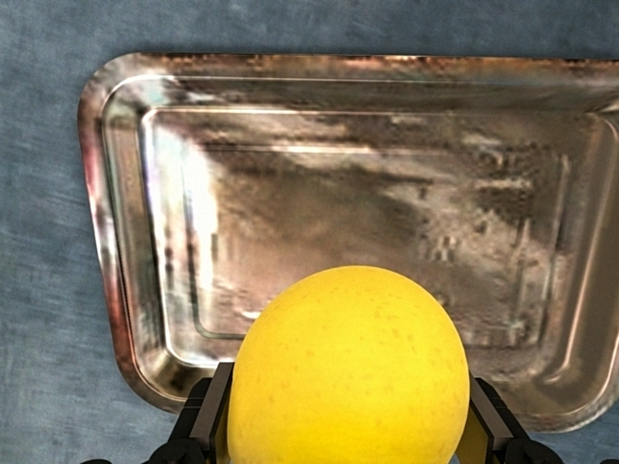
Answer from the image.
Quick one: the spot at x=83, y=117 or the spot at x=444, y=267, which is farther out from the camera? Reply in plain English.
Comparing the spot at x=83, y=117 and the spot at x=444, y=267, the more distant object is the spot at x=444, y=267.
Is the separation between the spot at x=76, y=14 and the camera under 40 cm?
yes
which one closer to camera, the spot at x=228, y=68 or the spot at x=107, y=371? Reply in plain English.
Of the spot at x=107, y=371 and the spot at x=228, y=68, the one nearer the lens is the spot at x=228, y=68.
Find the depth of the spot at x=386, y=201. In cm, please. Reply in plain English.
The range from the camera to the spot at x=386, y=201 is 19.6 cm.
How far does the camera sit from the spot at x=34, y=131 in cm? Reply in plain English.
From where the picture was taken, the spot at x=34, y=131 is about 19.4 cm away.
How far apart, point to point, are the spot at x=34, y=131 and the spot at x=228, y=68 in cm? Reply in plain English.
A string stretched from the spot at x=34, y=131 to the spot at x=228, y=68 would measure 10.8 cm.
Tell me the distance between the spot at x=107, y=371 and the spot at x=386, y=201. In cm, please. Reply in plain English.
The distance from the spot at x=107, y=371 to the spot at x=386, y=201 is 18.6 cm.
